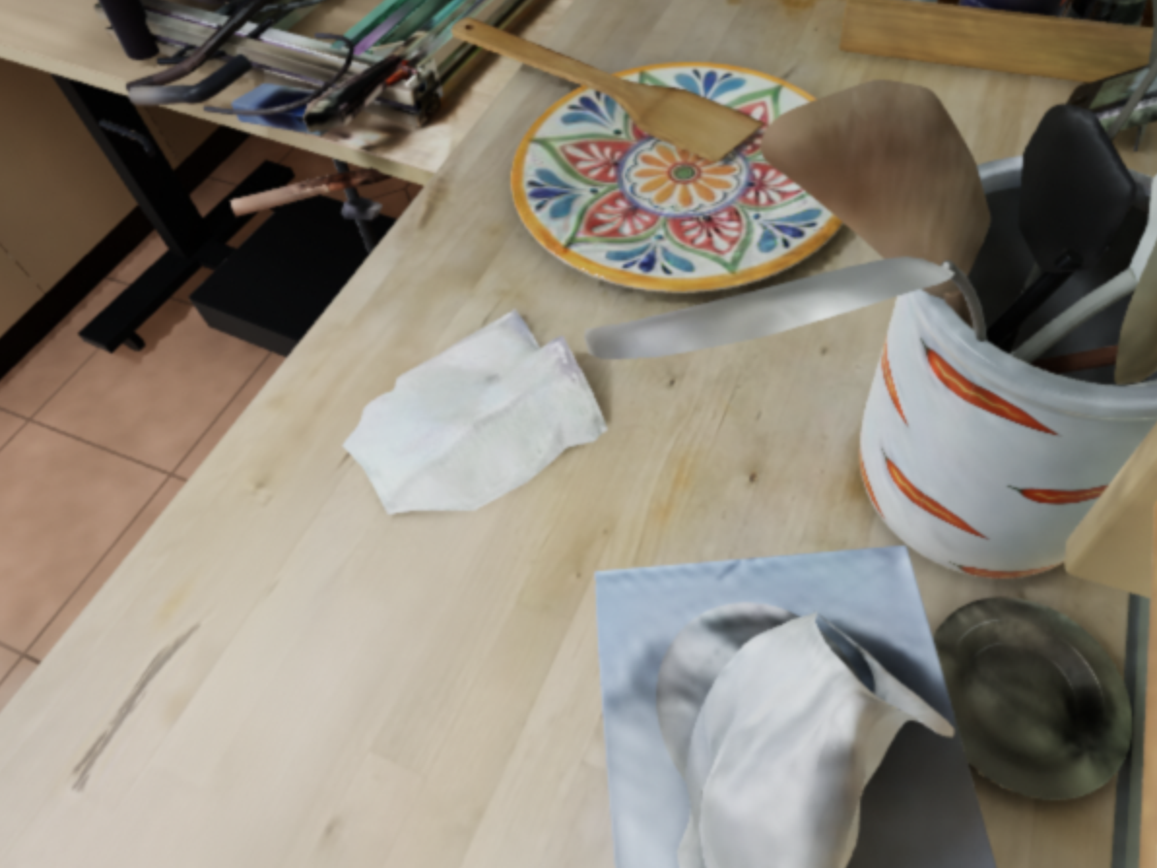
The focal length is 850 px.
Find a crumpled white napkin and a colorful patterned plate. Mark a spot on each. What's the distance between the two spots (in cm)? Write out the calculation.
Crumpled white napkin: at (497, 434), depth ~ 51.5 cm
Colorful patterned plate: at (635, 183), depth ~ 66.0 cm
Difference in the image plane ~ 20.0 cm
Depth difference = 66.0 - 51.5 = 14.5 cm
Straight-line distance = sqrt(difference in the image plane**2 + depth difference**2) = sqrt(20.0**2 + 14.5**2) = 24.7 cm
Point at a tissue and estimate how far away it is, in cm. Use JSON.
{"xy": [779, 758], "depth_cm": 21.4}
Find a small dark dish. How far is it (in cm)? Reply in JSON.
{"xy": [1060, 734], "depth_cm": 40.5}
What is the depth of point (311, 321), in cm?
157.8
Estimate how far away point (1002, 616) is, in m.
0.431
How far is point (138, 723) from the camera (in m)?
0.435
